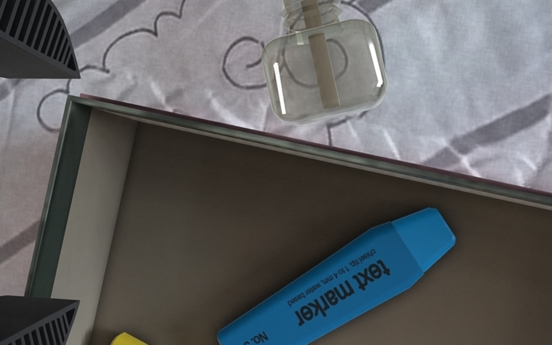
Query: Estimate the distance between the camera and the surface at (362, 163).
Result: 18.0 centimeters
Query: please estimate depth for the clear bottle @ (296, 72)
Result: 21.6 centimeters
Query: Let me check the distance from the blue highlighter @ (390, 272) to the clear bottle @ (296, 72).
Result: 8.2 centimeters
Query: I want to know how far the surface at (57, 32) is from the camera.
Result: 15.9 centimeters
